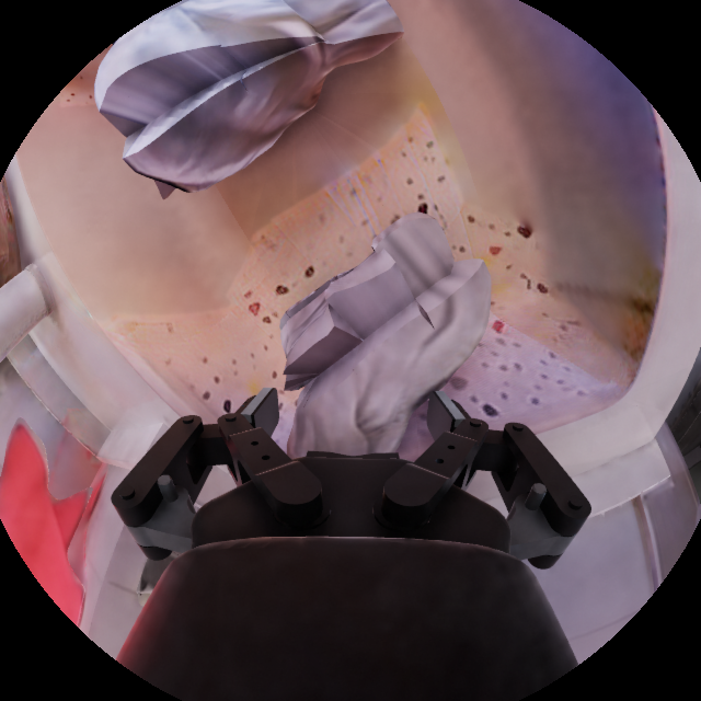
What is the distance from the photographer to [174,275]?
0.592 ft

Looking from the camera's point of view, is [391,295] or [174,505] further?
[391,295]

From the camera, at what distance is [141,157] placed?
6.4 cm

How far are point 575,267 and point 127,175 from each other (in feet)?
1.157

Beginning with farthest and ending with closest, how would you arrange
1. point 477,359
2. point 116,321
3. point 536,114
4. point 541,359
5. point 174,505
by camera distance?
point 477,359 > point 541,359 > point 116,321 > point 536,114 > point 174,505

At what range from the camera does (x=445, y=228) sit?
177 millimetres

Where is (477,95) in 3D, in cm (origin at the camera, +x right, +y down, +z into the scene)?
(8.6, -17.3, 10.8)

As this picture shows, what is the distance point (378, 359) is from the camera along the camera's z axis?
0.430ft

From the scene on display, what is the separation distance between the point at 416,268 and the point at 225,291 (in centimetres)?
17.2

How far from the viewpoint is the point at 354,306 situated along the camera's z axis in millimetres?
147

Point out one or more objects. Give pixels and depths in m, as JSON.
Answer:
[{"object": "lavender cloth", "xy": [403, 348], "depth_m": 0.128}]

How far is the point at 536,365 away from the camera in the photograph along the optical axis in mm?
157

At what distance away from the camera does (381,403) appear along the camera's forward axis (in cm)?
13.8

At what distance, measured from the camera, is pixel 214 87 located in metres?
0.067

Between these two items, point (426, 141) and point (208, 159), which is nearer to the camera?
point (208, 159)

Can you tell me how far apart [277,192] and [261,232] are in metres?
0.037

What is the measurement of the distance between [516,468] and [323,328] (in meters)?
0.114

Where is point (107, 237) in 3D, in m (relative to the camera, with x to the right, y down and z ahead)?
(-0.176, -0.082, 0.125)
